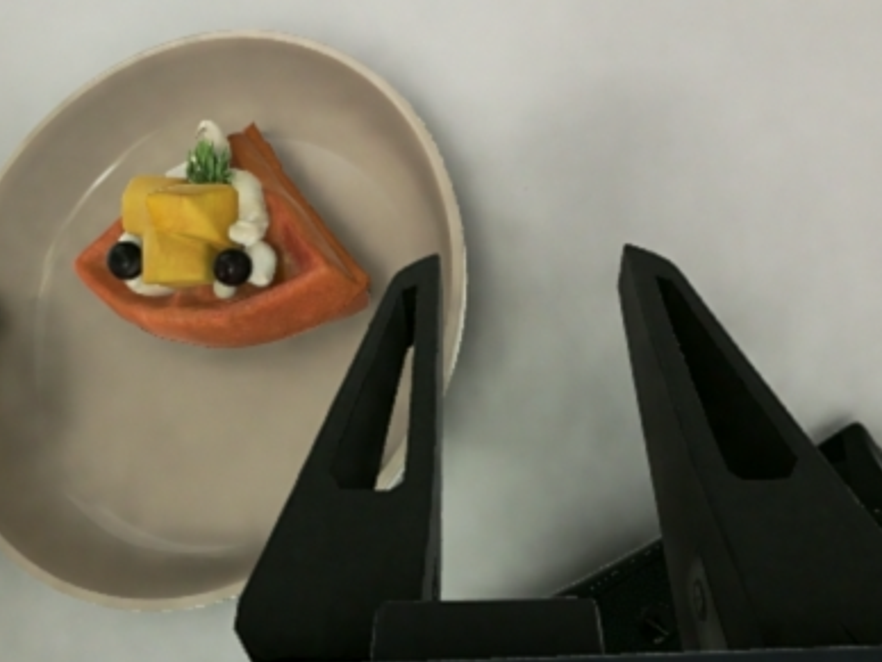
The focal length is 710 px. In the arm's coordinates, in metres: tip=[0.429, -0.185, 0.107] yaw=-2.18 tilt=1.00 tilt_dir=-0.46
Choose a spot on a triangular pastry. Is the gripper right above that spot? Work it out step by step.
Triangular pastry: at (210, 244)
Spot straight below the gripper: (600, 397)
Gap right in the image ≈ -0.115 m
Gap up in the image ≈ 0.050 m
Image right, in the arm's axes = (cos(yaw), sin(yaw)) = (cos(-2.18), sin(-2.18)) = (-0.572, -0.820)
Image up, in the arm's axes = (-sin(yaw), cos(yaw)) = (0.820, -0.572)
Move = gap right * image right + gap up * image up = -0.115 * (-0.572, -0.820) + 0.050 * (0.820, -0.572) = (0.107, 0.066) m
Target = tip + move = (0.429, -0.185) + (0.107, 0.066) = (0.536, -0.119) m
Distance to move = sqrt(0.107^2 + 0.066^2) = 0.126 m
Lined up (within 0.02 m)? 0.126 >= 0.02, so no
